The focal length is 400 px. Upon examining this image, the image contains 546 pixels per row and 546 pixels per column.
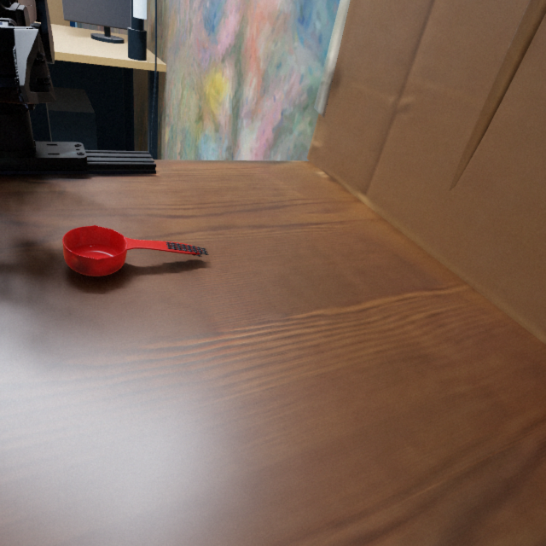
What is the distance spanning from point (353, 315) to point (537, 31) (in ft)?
1.28

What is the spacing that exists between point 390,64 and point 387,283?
384mm

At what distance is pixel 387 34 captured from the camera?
0.66m

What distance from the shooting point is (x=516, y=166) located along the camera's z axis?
0.49 meters

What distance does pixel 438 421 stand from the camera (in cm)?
35.4

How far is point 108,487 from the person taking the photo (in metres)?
0.26

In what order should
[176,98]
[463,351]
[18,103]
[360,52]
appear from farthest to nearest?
[176,98] > [360,52] > [18,103] > [463,351]

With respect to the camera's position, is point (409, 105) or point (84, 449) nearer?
point (84, 449)

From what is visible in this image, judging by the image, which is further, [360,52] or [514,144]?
[360,52]

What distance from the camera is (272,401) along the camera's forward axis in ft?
1.11

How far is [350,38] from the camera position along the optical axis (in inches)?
28.97

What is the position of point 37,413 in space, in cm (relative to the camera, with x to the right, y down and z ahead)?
(-17.4, 10.3, 29.3)

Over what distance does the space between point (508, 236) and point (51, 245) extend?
561 mm

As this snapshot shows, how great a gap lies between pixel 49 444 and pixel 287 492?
0.17m

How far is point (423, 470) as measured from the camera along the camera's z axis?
0.31 meters

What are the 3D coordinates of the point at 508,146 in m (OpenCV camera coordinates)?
(0.296, -0.159, 0.500)

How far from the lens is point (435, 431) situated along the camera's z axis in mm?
345
